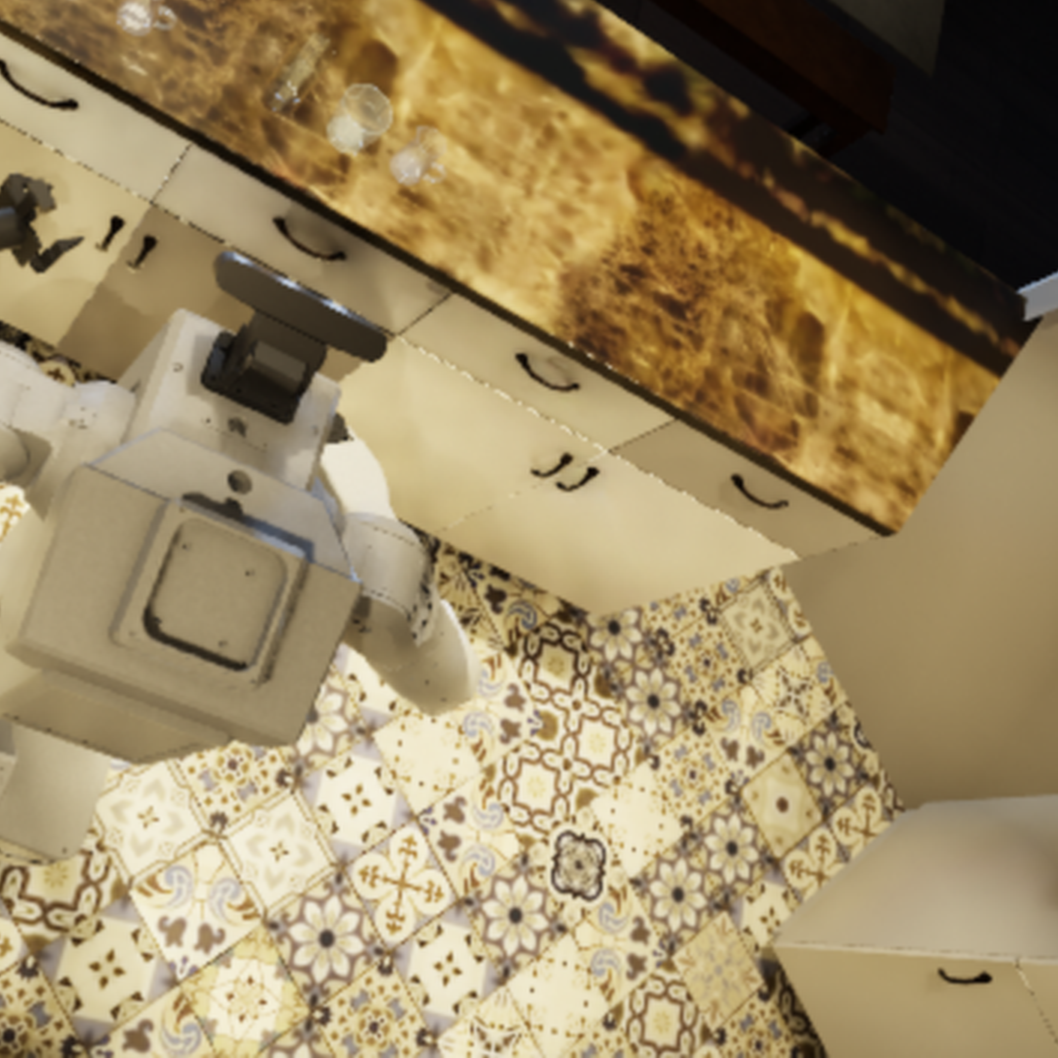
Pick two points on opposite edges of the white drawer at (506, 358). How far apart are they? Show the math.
True size ~ 44.1 cm
Edge pixels: (426, 314), (645, 434)
Apparent size = sqrt((645 - 426)**2 + (434 - 314)**2) = 250 px
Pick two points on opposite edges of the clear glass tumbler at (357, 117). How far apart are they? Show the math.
True size ~ 10.4 cm
Edge pixels: (332, 143), (383, 93)
Apparent size = sqrt((383 - 332)**2 + (143 - 93)**2) = 71 px
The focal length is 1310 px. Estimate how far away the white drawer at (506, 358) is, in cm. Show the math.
Distance = focal length * true size / apparent size = 1310 * 44.1 / 250 = 231.1 cm
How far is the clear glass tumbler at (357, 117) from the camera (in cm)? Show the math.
Distance = focal length * true size / apparent size = 1310 * 10.4 / 71 = 191.9 cm
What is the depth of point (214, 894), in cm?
260.1
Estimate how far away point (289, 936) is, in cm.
265.0
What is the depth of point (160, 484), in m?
1.122
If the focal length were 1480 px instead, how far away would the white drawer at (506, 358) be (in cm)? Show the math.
Distance = focal length * true size / apparent size = 1480 * 44.1 / 250 = 261.1 cm
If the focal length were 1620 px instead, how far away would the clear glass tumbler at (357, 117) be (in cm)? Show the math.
Distance = focal length * true size / apparent size = 1620 * 10.4 / 71 = 237.3 cm
